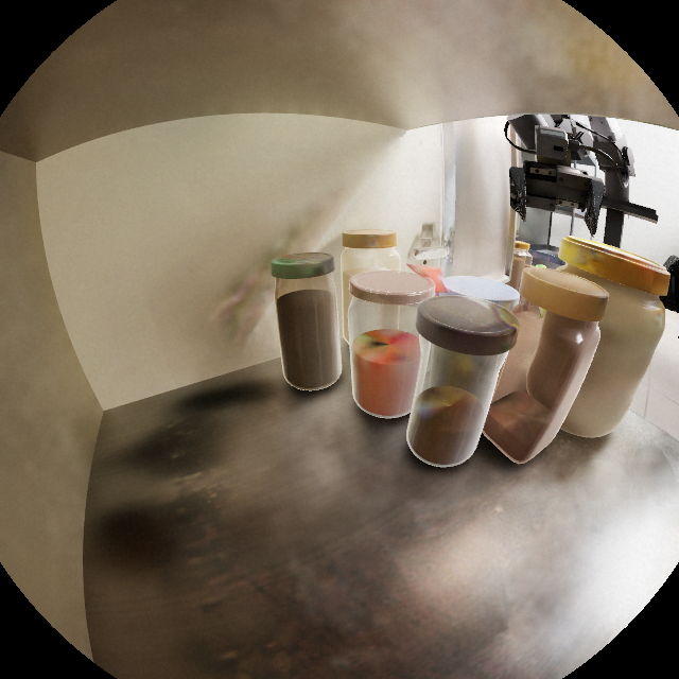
Input: Need depth of the surface at 474,205 from the camera. I need it in metres. Roughly is fine.
Output: 0.47 m
Input: The small jar at 468,370 from the dark jar at 308,350, distance (metres)? Roughly is fine.
Output: 0.15 m
Input: Am I right that the surface at 452,168 is closer to the camera than the dark jar at 308,350, or not?
Output: Nope
Input: From where this photo was taken, how far away is the small jar at 468,370 (metres)? Roughly is fine.
Output: 0.14 m
